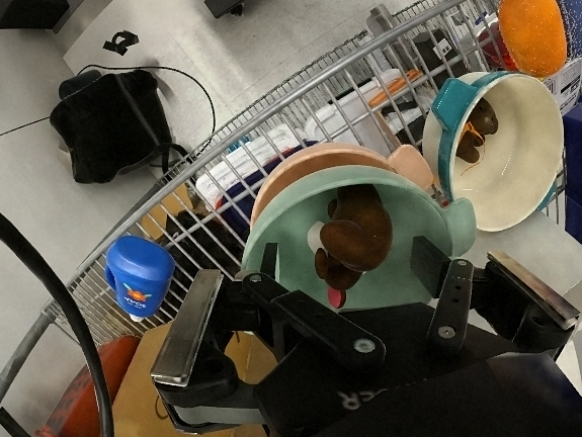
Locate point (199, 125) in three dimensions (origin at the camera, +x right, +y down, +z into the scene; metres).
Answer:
(-0.323, -0.322, 0.906)

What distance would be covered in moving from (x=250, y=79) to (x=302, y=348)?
909mm

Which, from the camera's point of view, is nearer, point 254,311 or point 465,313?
point 465,313

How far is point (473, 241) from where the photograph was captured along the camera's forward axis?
5.44 inches

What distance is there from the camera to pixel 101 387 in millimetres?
71

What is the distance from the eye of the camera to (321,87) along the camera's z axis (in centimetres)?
84.2

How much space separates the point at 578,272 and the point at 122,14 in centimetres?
125.2

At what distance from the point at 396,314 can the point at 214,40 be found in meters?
0.95

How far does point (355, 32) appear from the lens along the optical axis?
74.4 cm

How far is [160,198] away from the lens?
23.3 centimetres

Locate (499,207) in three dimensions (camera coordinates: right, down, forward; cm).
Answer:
(18.9, -0.5, 20.3)

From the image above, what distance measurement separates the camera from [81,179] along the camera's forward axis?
0.59 m

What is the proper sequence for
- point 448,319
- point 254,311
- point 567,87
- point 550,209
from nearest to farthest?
1. point 448,319
2. point 254,311
3. point 567,87
4. point 550,209

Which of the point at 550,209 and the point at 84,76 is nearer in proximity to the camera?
the point at 84,76

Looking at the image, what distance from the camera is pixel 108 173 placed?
24.51 inches

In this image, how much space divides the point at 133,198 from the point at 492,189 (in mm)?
959

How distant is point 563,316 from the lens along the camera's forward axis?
59 mm

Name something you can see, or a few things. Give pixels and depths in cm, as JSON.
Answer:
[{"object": "brown plush toy", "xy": [371, 238], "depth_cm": 12.7}, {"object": "blue soap bottle", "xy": [141, 279], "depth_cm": 22.9}]
